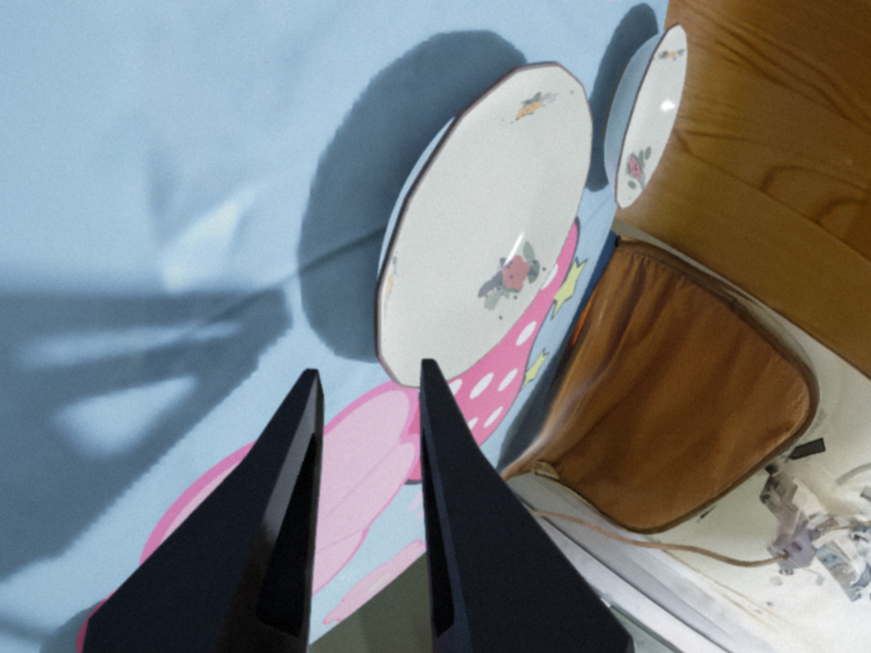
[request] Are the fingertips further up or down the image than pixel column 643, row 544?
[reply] up
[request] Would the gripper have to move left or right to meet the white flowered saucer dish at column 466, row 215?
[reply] right
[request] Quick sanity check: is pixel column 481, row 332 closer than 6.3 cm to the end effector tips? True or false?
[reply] false
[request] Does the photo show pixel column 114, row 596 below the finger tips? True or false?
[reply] true
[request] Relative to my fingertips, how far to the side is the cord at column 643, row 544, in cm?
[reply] right by 24.6 cm
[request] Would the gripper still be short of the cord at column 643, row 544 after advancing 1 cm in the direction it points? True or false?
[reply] true
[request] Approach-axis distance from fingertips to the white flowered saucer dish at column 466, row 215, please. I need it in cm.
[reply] approximately 5.8 cm
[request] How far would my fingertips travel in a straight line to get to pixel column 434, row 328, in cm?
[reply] approximately 5.7 cm
